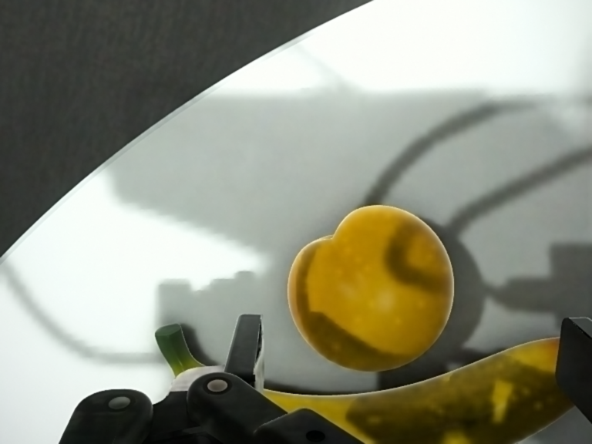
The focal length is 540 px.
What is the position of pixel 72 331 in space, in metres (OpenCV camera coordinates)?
(-0.098, 0.048, 0.236)

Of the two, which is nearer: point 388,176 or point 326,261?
point 326,261

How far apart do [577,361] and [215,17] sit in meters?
0.88

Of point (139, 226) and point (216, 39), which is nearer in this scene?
point (139, 226)

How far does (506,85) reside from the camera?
21.1cm

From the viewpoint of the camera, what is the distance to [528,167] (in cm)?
21.9

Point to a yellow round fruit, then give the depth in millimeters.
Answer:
[345, 298], 178 millimeters

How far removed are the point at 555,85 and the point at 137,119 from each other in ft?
2.76

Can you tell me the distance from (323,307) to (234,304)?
0.206ft

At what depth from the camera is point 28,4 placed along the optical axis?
90.4 cm

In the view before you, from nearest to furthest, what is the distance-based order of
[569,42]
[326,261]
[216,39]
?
[326,261]
[569,42]
[216,39]

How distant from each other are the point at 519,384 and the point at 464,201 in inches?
2.94

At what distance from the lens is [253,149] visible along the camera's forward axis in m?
0.22

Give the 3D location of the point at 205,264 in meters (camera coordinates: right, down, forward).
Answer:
(-0.038, 0.018, 0.228)

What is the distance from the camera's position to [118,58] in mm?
925

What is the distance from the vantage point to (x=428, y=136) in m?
0.22

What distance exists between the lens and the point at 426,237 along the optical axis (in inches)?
7.35

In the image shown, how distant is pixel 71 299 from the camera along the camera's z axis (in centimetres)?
23.2
